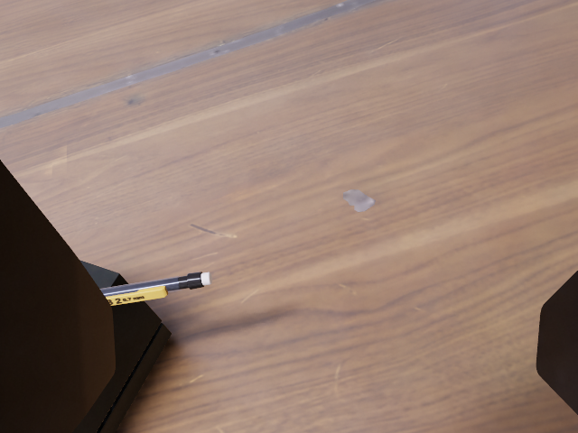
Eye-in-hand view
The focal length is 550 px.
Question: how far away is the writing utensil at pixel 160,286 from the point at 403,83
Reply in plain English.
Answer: Taking depth into account, the point at 403,83 and the writing utensil at pixel 160,286 are 27.1 cm apart.

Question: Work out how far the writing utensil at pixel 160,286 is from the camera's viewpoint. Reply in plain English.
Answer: Looking through the camera, the writing utensil at pixel 160,286 is about 26.5 cm away.

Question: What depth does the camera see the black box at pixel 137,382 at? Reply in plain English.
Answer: From where the picture was taken, the black box at pixel 137,382 is about 32.3 cm away.

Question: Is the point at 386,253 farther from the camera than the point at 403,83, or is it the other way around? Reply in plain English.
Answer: When the point at 386,253 and the point at 403,83 are compared by camera distance, the farther is the point at 403,83.

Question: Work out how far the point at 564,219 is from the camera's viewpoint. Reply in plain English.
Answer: Judging by eye, the point at 564,219 is 34.2 cm from the camera.

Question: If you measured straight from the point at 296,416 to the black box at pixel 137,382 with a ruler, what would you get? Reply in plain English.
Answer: The direct distance between the point at 296,416 and the black box at pixel 137,382 works out to 9.6 cm.

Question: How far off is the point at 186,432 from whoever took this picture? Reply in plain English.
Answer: The picture puts the point at 186,432 at a depth of 31.0 cm.

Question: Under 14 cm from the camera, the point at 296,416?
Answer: nope

